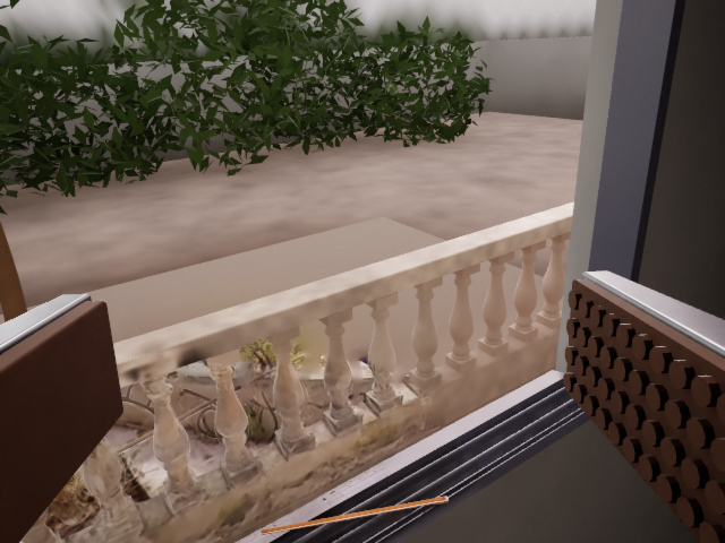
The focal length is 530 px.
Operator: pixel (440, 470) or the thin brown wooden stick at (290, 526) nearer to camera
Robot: the thin brown wooden stick at (290, 526)
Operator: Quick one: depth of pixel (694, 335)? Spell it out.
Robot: sixty millimetres
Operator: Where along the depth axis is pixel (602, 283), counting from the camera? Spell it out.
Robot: eighty-two millimetres
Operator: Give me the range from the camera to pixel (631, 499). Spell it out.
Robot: one thousand one hundred seventy-five millimetres
